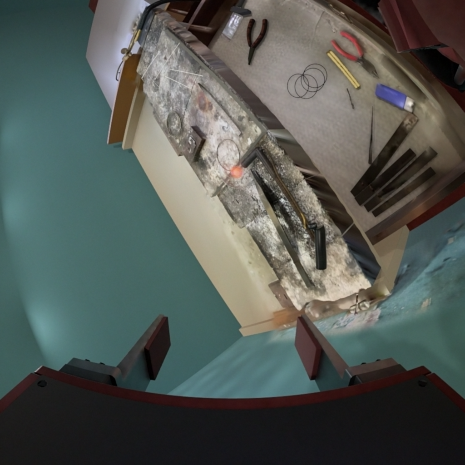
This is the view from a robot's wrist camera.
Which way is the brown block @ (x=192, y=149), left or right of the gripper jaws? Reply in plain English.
From the hand's current position, the brown block @ (x=192, y=149) is to the left.

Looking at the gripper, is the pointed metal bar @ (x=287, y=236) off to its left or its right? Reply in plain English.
To line up with the pointed metal bar @ (x=287, y=236), the gripper must shift right.

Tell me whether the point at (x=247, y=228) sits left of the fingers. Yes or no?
no

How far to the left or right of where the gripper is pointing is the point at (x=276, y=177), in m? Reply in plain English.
The off-center distance of the point at (x=276, y=177) from the gripper centerline is 0.071 meters to the right.

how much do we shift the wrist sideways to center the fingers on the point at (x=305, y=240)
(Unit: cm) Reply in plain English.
The left-right offset of the point at (x=305, y=240) with respect to the end effector is 12.3 centimeters to the right.

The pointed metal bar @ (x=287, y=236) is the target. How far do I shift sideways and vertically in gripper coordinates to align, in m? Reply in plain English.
The in-plane displacement from the gripper axis to the pointed metal bar @ (x=287, y=236) amounts to 0.094 meters to the right and 0.037 meters up.

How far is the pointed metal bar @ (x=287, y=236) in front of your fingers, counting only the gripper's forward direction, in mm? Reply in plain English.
Along the gripper's pointing direction, the pointed metal bar @ (x=287, y=236) lies ahead of the fingertips by 262 millimeters.

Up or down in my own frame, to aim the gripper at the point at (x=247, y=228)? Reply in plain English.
To aim directly at the point at (x=247, y=228), the end effector must shift, in its own frame, up.

